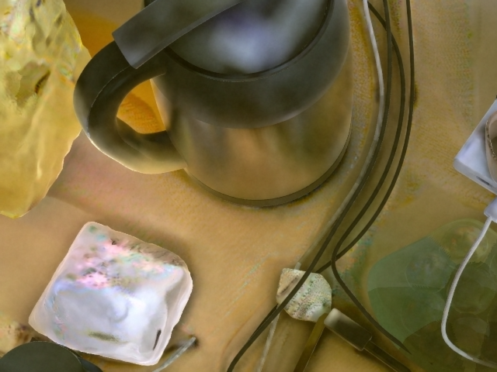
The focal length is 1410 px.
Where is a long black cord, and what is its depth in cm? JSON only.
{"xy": [298, 286], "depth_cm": 111.5}
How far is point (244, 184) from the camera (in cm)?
109.8
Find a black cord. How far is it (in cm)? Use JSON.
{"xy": [363, 210], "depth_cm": 114.3}
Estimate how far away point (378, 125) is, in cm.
116.7
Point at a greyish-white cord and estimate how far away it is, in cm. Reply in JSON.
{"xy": [305, 255], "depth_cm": 113.3}
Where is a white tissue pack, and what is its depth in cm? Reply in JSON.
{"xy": [145, 281], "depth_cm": 109.0}
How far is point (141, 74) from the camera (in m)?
0.95
